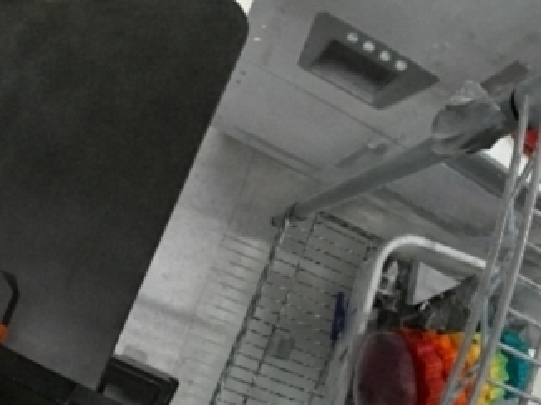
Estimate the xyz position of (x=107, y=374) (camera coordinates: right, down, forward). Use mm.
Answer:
(-71, 76, 221)

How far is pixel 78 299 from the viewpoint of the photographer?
192 millimetres

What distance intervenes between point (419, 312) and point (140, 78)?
694mm

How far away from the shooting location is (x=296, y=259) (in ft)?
3.309

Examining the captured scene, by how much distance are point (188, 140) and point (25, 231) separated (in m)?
0.073

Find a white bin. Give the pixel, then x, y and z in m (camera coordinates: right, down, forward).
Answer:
[447, 263], at (0.277, 0.088, 0.808)

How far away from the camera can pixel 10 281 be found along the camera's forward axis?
0.576 ft

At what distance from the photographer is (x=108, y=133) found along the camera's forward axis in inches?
8.06

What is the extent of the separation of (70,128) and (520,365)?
0.697 m

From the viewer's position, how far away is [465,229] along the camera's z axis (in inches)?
34.97

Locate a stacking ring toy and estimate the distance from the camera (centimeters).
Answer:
(377, 394), 64.7 centimeters

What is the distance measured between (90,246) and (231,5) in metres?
0.120

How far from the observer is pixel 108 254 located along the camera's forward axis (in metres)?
0.197

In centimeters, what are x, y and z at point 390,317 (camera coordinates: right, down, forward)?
(18.9, 17.3, 80.9)

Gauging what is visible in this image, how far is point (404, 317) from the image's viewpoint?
80.7cm

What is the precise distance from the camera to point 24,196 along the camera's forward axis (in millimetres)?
193
